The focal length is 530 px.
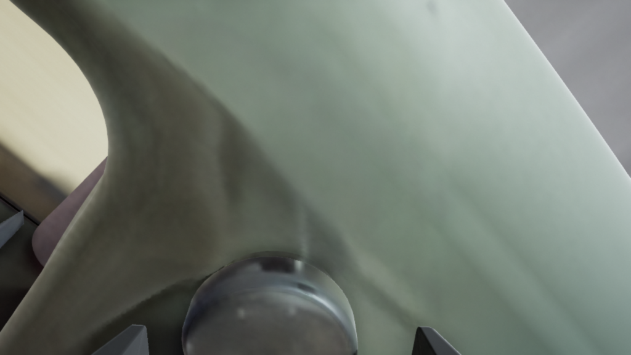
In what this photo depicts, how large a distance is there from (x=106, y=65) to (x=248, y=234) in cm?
4.4

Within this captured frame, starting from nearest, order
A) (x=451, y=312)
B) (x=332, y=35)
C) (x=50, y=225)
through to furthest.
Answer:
(x=332, y=35) < (x=451, y=312) < (x=50, y=225)

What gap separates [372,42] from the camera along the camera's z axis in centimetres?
9.8

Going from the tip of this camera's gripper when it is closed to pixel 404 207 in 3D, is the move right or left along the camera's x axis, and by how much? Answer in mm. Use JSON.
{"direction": "right", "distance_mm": 26}

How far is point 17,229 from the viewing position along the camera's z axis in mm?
252

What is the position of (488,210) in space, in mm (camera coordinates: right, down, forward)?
(37, 7, 113)

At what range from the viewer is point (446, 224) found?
0.372ft

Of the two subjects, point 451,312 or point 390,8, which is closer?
point 390,8

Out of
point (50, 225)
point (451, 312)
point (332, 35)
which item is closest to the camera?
point (332, 35)

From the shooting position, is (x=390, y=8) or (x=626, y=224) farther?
(x=626, y=224)

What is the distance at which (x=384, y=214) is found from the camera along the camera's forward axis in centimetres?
11.2

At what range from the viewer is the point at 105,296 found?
123mm

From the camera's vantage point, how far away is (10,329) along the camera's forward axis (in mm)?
138

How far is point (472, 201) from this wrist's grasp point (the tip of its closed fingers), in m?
0.050

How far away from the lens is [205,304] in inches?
4.15

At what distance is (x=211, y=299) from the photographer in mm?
105

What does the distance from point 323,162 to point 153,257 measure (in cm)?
4.4

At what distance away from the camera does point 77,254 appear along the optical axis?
12.3 cm

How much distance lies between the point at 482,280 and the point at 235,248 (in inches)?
2.20

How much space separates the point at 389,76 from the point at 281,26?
22mm

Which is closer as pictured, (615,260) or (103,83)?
(103,83)

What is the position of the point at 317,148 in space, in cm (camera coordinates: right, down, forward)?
(0.0, -0.6, 10.4)

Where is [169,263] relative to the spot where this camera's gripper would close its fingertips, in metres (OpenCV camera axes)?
(-0.025, -0.016, 0.009)

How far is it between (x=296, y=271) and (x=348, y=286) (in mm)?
20

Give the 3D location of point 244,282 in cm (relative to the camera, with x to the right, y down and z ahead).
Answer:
(-1.4, 2.0, 10.4)
